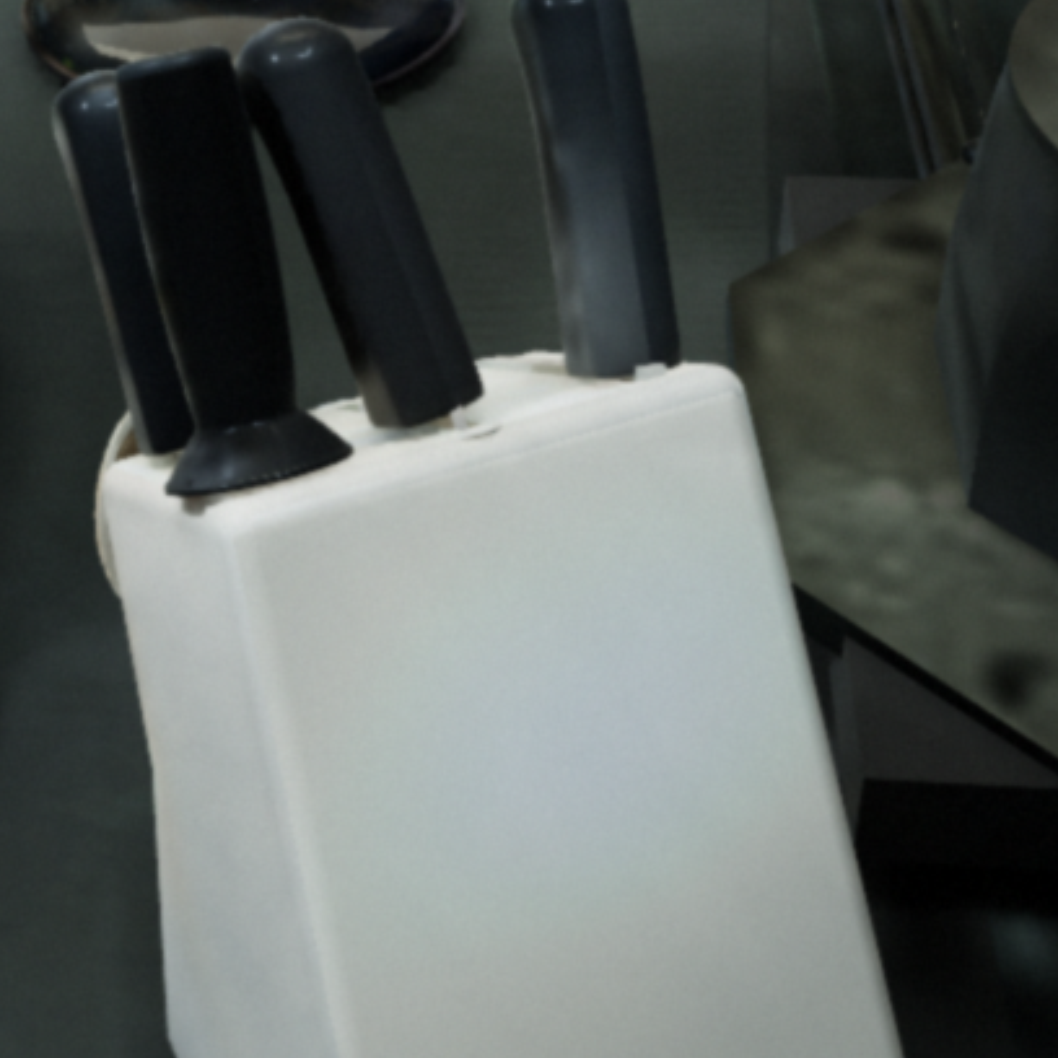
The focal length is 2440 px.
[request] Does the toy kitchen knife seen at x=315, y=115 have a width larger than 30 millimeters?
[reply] No
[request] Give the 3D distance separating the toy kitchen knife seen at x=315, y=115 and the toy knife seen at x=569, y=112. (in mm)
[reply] 33
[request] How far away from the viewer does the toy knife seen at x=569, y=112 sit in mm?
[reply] 306
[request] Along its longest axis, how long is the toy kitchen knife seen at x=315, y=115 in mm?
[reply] 53
